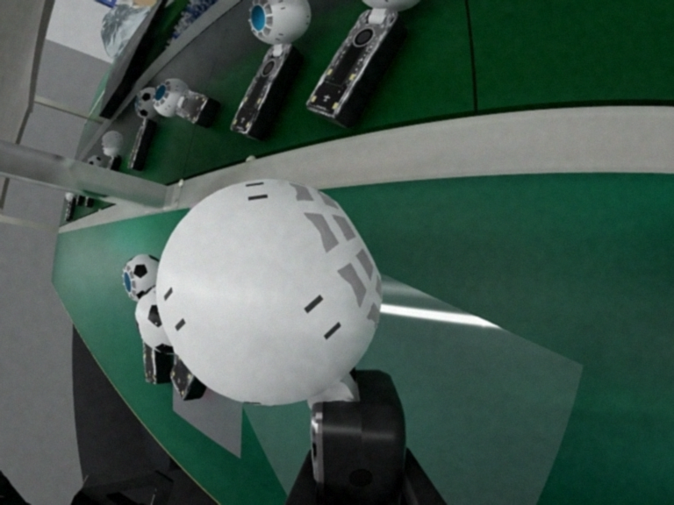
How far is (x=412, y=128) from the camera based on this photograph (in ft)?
0.75

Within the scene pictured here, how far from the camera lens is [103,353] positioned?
0.63 metres

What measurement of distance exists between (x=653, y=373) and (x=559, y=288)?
0.07 meters

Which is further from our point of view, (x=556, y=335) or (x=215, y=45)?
(x=215, y=45)

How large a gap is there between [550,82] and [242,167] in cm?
30.1

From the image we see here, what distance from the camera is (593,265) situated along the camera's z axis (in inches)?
5.68

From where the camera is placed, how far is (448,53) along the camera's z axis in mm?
218

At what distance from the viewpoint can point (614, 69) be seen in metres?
0.14

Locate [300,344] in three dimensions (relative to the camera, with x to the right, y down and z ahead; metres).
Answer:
(-0.008, 0.019, 0.069)

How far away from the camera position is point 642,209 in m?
0.13

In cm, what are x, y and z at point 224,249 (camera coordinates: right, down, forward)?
(-2.4, -0.1, 6.8)

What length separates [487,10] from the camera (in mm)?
200

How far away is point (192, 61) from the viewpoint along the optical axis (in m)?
0.55

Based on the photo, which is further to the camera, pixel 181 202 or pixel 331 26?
pixel 181 202

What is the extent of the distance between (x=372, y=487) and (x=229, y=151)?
1.247 ft

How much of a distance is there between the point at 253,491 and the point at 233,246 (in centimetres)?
32.0

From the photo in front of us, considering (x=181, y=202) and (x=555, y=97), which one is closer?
(x=555, y=97)
